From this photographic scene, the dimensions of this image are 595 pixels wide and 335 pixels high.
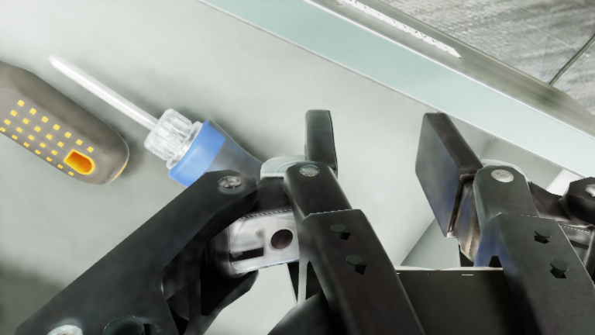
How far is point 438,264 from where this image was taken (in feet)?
0.94

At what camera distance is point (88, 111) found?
10.78 inches

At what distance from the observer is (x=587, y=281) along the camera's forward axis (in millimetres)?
81

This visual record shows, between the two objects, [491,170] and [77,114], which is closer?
[491,170]

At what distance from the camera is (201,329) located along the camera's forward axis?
106mm

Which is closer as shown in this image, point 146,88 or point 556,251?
point 556,251

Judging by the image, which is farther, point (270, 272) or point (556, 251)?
point (270, 272)

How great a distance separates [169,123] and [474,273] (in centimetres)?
18.8

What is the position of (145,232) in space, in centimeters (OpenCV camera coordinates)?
(-2.9, 1.2, 9.6)

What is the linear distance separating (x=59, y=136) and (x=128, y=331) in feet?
0.67

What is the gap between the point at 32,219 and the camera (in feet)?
1.01

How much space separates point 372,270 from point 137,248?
4.2 centimetres

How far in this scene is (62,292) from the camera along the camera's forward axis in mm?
81

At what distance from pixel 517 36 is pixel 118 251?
0.98 meters

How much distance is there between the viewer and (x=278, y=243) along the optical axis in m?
0.12

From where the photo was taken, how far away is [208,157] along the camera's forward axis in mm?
250

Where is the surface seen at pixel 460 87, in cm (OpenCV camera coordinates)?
(6.1, -3.0, 19.1)
